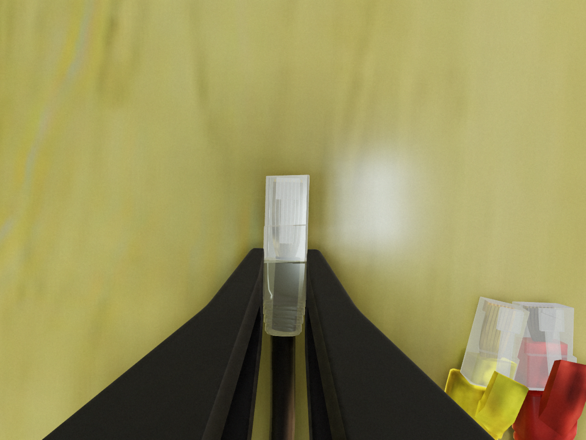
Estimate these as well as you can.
<question>Looking at this photo, what's the depth of the surface at x=431, y=416?</question>
<answer>5.4 cm</answer>
<question>I want to know how far the surface at x=259, y=329 is from the camera.</question>
<answer>10.6 cm</answer>
<question>Can you see whether the black network cable @ x=283, y=363 or the surface at x=330, y=316 is farther from the camera?</question>
<answer>The black network cable @ x=283, y=363</answer>
<question>When you look at this photo, can you tell me which of the two, the surface at x=245, y=417 or the surface at x=398, y=368, is positioned farther away from the camera that took it?</question>
<answer>The surface at x=245, y=417</answer>
